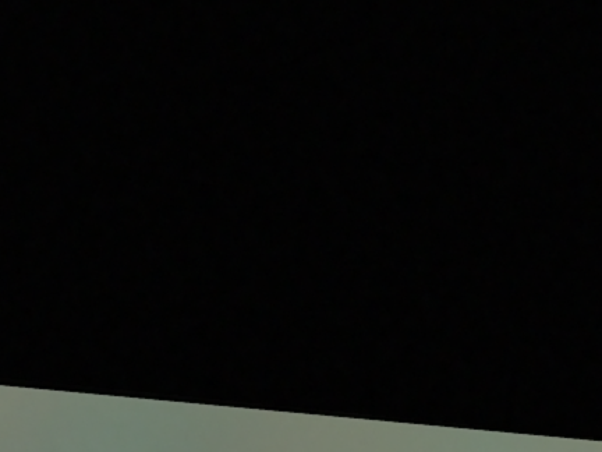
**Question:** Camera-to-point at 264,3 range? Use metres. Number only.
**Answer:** 3.62

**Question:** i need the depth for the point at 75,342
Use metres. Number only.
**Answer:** 3.76

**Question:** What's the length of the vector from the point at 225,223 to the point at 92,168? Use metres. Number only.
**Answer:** 0.15

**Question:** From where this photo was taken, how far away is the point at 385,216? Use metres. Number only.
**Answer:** 3.74

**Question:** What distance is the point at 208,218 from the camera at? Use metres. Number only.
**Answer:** 3.71

